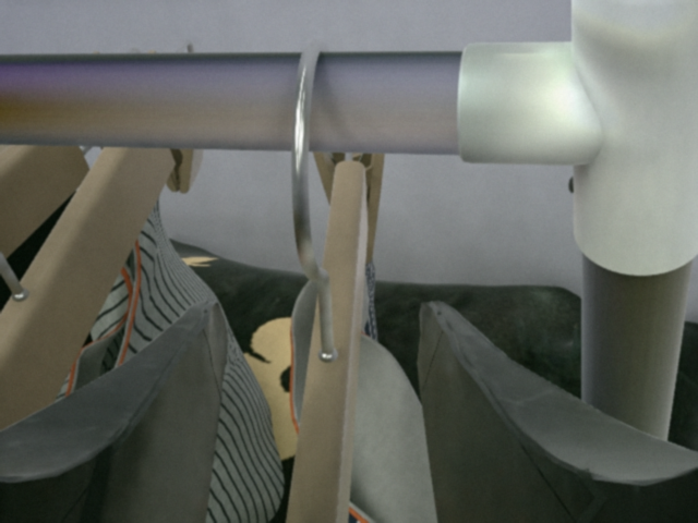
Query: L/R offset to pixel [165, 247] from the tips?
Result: Roughly 8.1cm left.
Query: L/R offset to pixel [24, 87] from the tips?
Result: Roughly 5.9cm left.
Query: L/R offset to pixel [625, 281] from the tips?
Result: Roughly 5.9cm right.
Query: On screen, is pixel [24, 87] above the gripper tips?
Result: Yes.
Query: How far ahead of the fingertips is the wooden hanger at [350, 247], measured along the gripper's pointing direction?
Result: Roughly 5.7cm.
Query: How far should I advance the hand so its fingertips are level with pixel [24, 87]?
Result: 3.9cm forward.
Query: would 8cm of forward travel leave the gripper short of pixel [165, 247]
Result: Yes.
